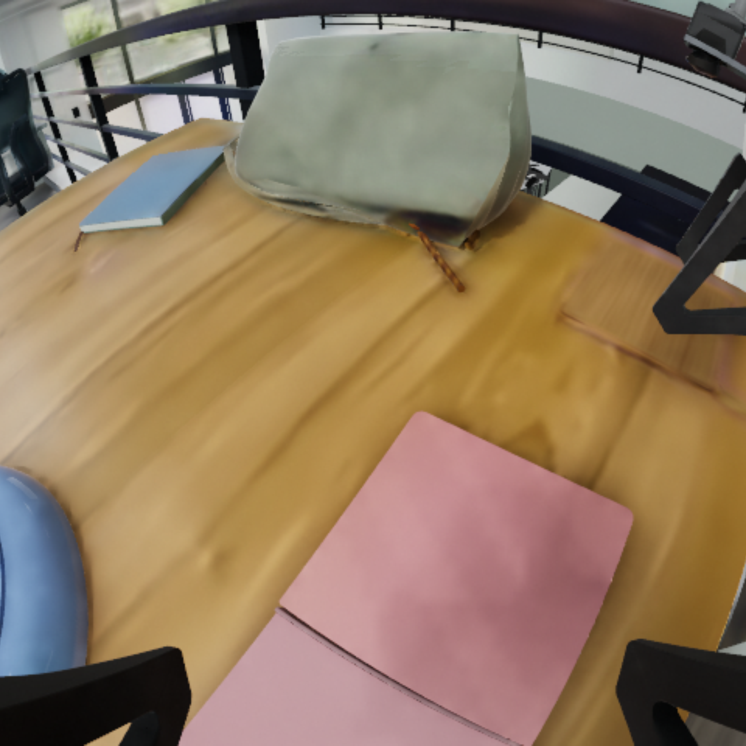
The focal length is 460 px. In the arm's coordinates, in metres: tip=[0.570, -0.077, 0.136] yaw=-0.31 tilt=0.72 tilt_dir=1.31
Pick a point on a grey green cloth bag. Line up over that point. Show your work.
Grey green cloth bag: pixel (339, 135)
Spot straight below the gripper: (408, 691)
Gap right in the picture: about -0.053 m
Gap up in the picture: about 0.426 m
Picture right, in the arm's axes = (cos(yaw), sin(yaw)) = (cos(-0.31), sin(-0.31)) = (0.952, -0.305)
Picture up, in the arm's axes = (-sin(yaw), cos(yaw)) = (0.305, 0.952)
Move = gap right * picture right + gap up * picture up = -0.053 * (0.952, -0.305) + 0.426 * (0.305, 0.952) = (0.079, 0.422) m
Goal = tip + move = (0.570, -0.077) + (0.079, 0.422) = (0.649, 0.345) m
Distance to move = sqrt(0.079^2 + 0.422^2) = 0.429 m
Lined up already (within 0.02 m)? 0.429 >= 0.02, so no
